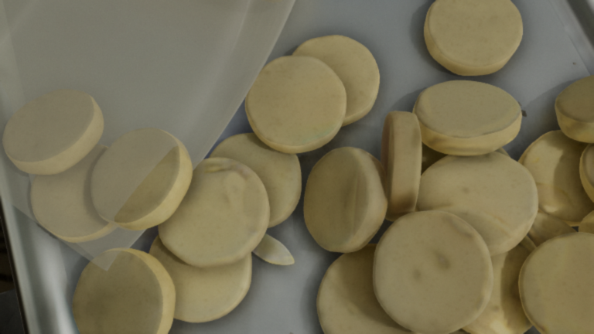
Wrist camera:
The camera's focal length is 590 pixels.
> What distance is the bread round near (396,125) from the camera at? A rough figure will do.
27 cm
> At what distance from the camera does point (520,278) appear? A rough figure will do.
26 cm
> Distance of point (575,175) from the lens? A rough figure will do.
30 cm
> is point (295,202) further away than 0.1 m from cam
yes
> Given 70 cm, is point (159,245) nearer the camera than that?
yes
